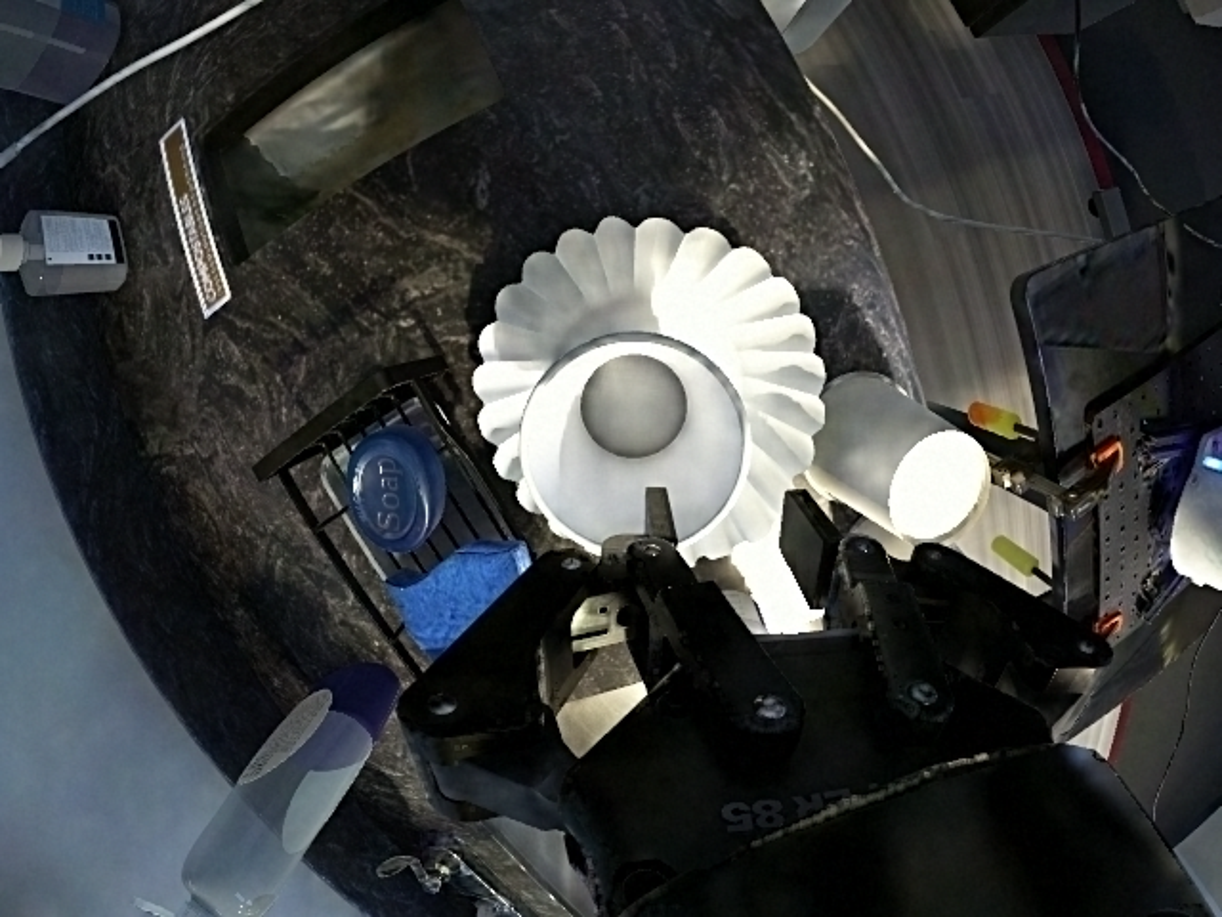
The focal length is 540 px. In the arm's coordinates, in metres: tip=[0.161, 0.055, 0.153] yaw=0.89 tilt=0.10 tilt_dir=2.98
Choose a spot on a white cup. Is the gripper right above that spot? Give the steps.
White cup: at (604, 423)
Where the gripper would land: (689, 433)
Error right in the picture ≈ -0.046 m
Error up in the picture ≈ 0.001 m
Picture right, in the arm's axes = (cos(yaw), sin(yaw)) = (cos(0.89), sin(0.89)) = (0.629, 0.777)
Picture up, in the arm's axes = (-sin(yaw), cos(yaw)) = (-0.777, 0.629)
Move = error right × picture right + error up × picture up = -0.046 × (0.629, 0.777) + 0.001 × (-0.777, 0.629) = (-0.030, -0.035) m
Goal = tip + move = (0.161, 0.055) + (-0.030, -0.035) = (0.131, 0.020) m
Length of the move = √((-0.030)² + (-0.035)²) = 0.046 m
Lined up (within 0.02 m)? 0.046 ≥ 0.02, so no
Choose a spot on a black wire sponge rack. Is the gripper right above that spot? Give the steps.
Black wire sponge rack: at (319, 442)
Where the gripper would land: (689, 433)
Error right in the picture ≈ -0.226 m
Error up in the picture ≈ -0.010 m
Picture right, in the arm's axes = (cos(yaw), sin(yaw)) = (cos(0.89), sin(0.89)) = (0.629, 0.777)
Picture up, in the arm's axes = (-sin(yaw), cos(yaw)) = (-0.777, 0.629)
Move = error right × picture right + error up × picture up = -0.226 × (0.629, 0.777) + (-0.010) × (-0.777, 0.629) = (-0.134, -0.182) m
Goal = tip + move = (0.161, 0.055) + (-0.134, -0.182) = (0.027, -0.127) m
Length of the move = √((-0.134)² + (-0.182)²) = 0.226 m
Lined up (within 0.02 m)? 0.226 ≥ 0.02, so no
